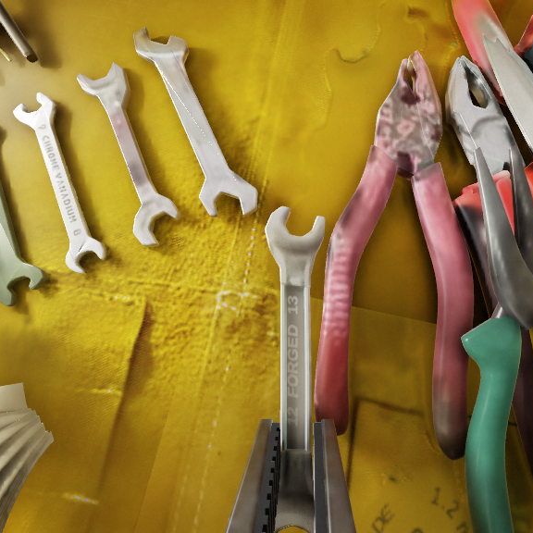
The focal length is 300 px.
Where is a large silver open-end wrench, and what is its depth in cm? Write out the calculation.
Pixel: (299, 494)
Edge pixels: (284, 528), (294, 235)
Span in the image = sqrt((294 - 284)**2 + (528 - 235)**2) = 293 px
Actual span ~ 11.3 cm
Distance = focal length * actual span / span in the image = 300 * 11.3 / 293 = 11.6 cm
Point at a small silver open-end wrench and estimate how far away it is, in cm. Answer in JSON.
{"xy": [71, 206], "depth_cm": 16.8}
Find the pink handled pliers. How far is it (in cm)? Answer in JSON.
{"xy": [403, 133], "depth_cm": 17.6}
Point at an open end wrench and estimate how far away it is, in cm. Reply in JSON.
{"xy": [152, 204], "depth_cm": 16.9}
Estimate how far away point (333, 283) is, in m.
0.150
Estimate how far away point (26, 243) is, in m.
0.168
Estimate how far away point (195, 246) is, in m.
0.169
